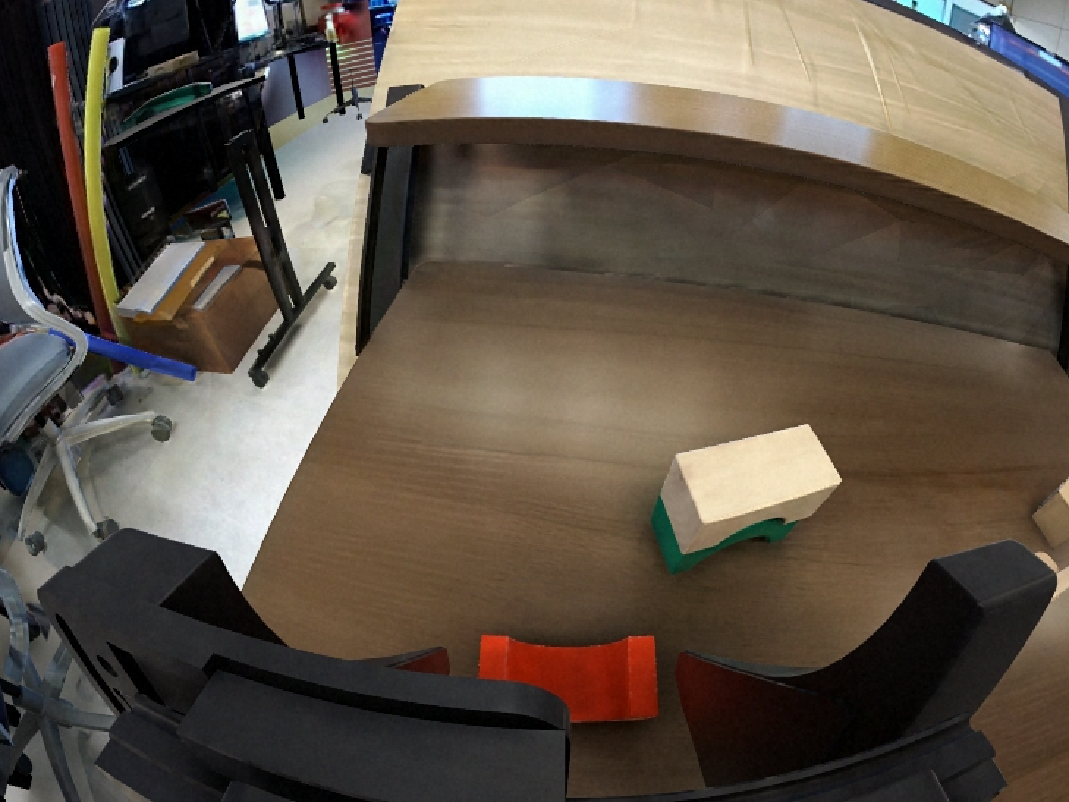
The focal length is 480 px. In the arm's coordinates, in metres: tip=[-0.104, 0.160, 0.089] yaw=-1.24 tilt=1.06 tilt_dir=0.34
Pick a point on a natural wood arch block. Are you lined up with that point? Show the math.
Natural wood arch block: pixel (713, 488)
Where the gripper would land if it went straight down: (561, 675)
Offset right in the picture: about 0.050 m
Offset up in the picture: about 0.054 m
Picture right, in the arm's axes = (cos(yaw), sin(yaw)) = (cos(-1.24), sin(-1.24)) = (0.325, -0.946)
Picture up, in the arm's axes = (-sin(yaw), cos(yaw)) = (0.946, 0.325)
Move = offset right * picture right + offset up * picture up = 0.050 * (0.325, -0.946) + 0.054 * (0.946, 0.325) = (0.067, -0.030) m
New position = tip + move = (-0.104, 0.160) + (0.067, -0.030) = (-0.037, 0.130) m
Distance to move = sqrt(0.067^2 + (-0.030)^2) = 0.073 m
Lined up (within 0.02 m)? 0.073 >= 0.02, so no
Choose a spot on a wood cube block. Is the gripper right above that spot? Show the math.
Wood cube block: pixel (1049, 519)
Where the gripper would land if it went straight down: (561, 675)
Offset right in the picture: about 0.305 m
Offset up in the picture: about 0.037 m
Picture right, in the arm's axes = (cos(yaw), sin(yaw)) = (cos(-1.24), sin(-1.24)) = (0.325, -0.946)
Picture up, in the arm's axes = (-sin(yaw), cos(yaw)) = (0.946, 0.325)
Move = offset right * picture right + offset up * picture up = 0.305 * (0.325, -0.946) + 0.037 * (0.946, 0.325) = (0.134, -0.277) m
New position = tip + move = (-0.104, 0.160) + (0.134, -0.277) = (0.030, -0.117) m
Distance to move = sqrt(0.134^2 + (-0.277)^2) = 0.308 m
Lined up (within 0.02 m)? 0.308 >= 0.02, so no
